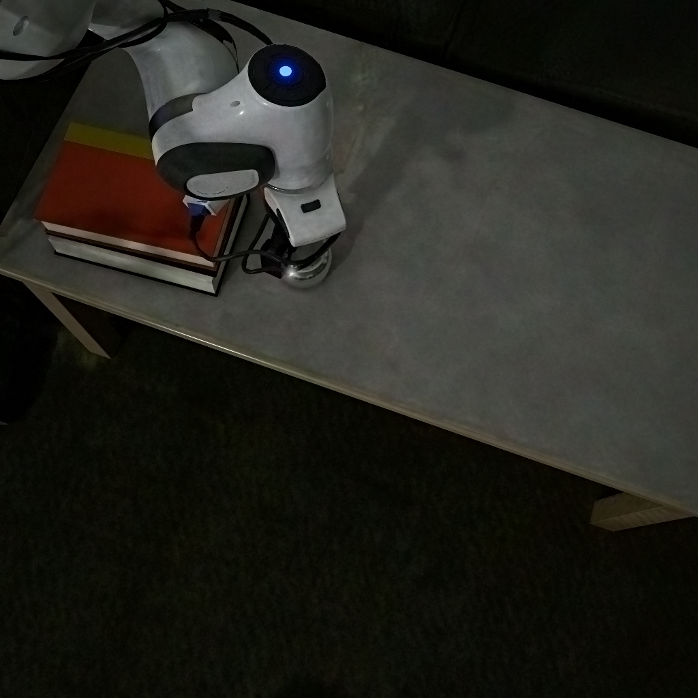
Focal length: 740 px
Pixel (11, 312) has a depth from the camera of 138 cm.
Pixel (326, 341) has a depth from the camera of 102 cm.
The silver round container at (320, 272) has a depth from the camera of 101 cm.
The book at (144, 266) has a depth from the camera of 101 cm.
